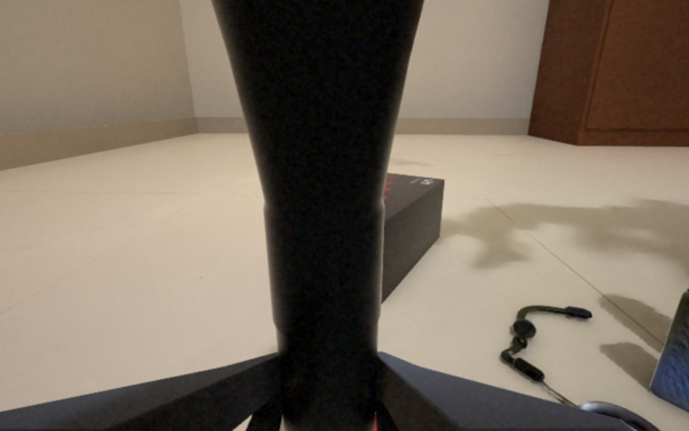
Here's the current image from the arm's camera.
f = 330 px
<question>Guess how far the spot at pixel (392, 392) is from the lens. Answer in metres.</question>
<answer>around 0.07 m</answer>
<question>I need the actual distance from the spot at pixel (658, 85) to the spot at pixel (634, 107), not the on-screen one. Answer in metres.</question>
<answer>around 0.12 m</answer>
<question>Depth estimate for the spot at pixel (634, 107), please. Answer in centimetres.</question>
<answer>around 143 cm</answer>
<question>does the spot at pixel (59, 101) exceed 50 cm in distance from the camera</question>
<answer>yep</answer>
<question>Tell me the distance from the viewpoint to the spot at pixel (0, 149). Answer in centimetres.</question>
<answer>around 99 cm</answer>
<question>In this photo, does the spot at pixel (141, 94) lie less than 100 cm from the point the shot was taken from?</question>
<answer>nope</answer>
